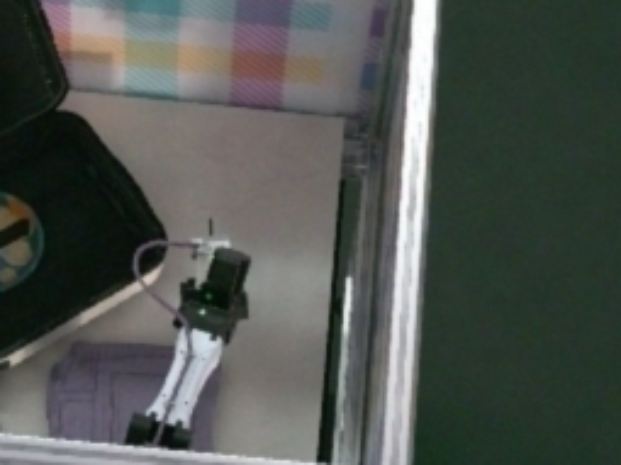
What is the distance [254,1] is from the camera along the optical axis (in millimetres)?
4411

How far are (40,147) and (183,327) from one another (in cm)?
64.7

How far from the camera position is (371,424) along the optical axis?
14.551 ft

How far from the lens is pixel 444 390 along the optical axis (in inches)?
209.51

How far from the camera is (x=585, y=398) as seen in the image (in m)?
5.33

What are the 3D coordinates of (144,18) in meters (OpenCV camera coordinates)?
(-0.263, -0.341, 4.487)

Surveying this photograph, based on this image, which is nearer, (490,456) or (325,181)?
(325,181)

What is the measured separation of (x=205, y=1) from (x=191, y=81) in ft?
0.86

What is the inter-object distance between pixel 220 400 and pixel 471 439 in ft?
3.07

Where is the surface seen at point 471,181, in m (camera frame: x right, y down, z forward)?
(0.314, -0.100, 5.515)

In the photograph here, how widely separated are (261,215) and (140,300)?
9.84 inches

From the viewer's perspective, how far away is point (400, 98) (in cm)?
448.8

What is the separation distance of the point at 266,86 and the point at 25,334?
0.58 m

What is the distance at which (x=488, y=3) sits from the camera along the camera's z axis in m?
5.69

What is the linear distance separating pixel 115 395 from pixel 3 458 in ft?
3.55

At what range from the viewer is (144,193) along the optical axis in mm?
4615

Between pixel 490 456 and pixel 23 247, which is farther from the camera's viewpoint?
pixel 490 456

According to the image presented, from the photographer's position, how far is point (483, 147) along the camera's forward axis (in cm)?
554.9

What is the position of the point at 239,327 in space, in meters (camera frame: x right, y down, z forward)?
(-0.113, 0.152, 4.523)

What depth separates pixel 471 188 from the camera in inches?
216.86
